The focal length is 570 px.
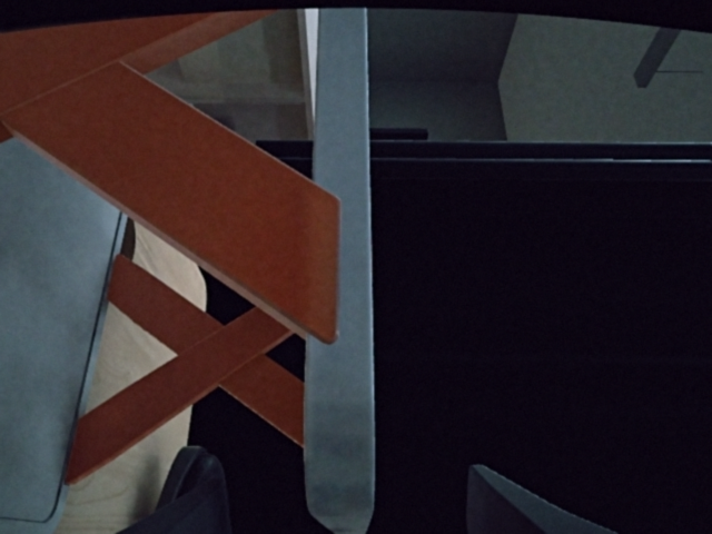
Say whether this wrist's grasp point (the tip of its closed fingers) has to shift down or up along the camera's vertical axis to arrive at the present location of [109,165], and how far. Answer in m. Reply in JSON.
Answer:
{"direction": "up", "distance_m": 0.072}

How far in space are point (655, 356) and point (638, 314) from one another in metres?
0.135

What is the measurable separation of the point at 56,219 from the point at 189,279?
11.80 inches

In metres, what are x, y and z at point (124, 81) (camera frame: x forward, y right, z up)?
(0.139, -0.057, 0.045)

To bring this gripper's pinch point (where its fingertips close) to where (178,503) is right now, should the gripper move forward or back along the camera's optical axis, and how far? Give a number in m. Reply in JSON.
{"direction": "back", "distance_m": 0.021}

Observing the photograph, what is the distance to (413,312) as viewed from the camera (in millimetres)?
1702

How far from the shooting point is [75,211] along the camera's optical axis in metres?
0.330

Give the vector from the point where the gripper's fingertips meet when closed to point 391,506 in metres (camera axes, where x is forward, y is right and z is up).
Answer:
(1.423, 0.097, -0.602)

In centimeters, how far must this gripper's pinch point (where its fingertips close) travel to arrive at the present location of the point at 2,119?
11.7

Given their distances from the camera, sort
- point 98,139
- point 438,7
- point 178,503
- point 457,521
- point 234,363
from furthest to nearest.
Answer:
point 457,521 > point 234,363 > point 98,139 > point 178,503 > point 438,7

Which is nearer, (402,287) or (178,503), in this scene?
(178,503)

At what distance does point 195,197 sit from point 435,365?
1573 mm

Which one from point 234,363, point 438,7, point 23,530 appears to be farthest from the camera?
point 234,363

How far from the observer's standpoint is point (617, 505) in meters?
1.551

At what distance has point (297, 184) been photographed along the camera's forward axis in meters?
0.126

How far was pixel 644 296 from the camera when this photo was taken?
175.6 cm

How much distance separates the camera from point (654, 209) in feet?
5.695

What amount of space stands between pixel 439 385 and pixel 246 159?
5.237 feet

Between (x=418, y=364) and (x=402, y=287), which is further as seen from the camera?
(x=402, y=287)

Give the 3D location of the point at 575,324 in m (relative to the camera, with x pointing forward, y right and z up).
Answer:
(1.703, 0.658, -0.172)

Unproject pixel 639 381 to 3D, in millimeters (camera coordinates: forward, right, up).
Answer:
(1650, 822, -331)

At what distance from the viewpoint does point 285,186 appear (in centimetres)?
12.5

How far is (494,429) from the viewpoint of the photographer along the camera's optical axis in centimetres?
158.3

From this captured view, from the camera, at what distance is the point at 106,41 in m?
0.144

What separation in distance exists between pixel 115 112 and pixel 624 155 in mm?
1721

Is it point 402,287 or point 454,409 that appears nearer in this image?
point 454,409

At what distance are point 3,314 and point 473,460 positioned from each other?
4.919 ft
